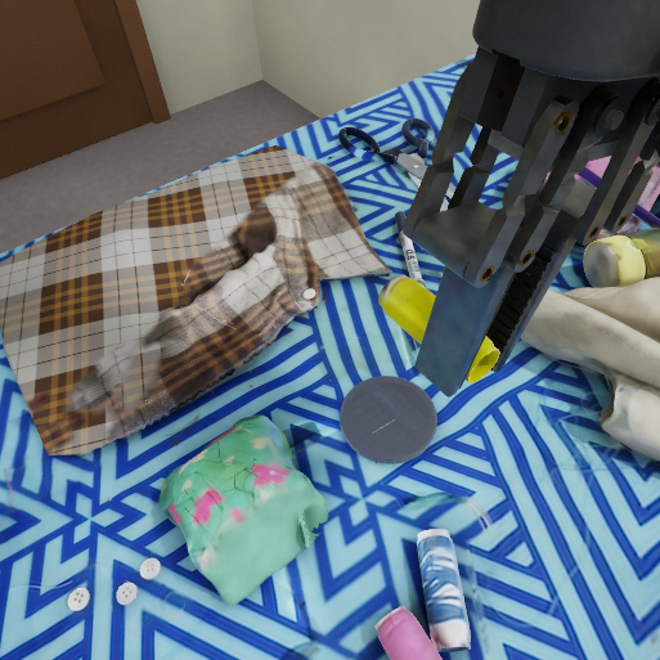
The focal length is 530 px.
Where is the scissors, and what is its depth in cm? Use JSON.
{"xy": [413, 167], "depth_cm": 51.0}
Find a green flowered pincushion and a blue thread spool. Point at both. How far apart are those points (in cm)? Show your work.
Green flowered pincushion: at (232, 530), depth ≈ 28.2 cm
Blue thread spool: at (439, 547), depth ≈ 28.4 cm
Gap in the image plane ≈ 11.2 cm
Depth gap = 28.4 - 28.2 = 0.2 cm
Distance = sqrt(gap in the image plane^2 + depth gap^2) = sqrt(11.2^2 + 0.2^2) = 11.2 cm
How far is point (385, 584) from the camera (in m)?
0.293
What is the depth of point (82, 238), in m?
0.467
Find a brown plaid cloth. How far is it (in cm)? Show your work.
Position in the image: (182, 314)
Opposite edges: (14, 373), (351, 205)
Span in the image = sqrt((351 - 14)^2 + (373 - 205)^2) = 377 px
Real span ≈ 31.1 cm
Depth = focal length * real span / span in the image = 530 * 31.1 / 377 = 43.7 cm
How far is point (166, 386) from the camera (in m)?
0.371
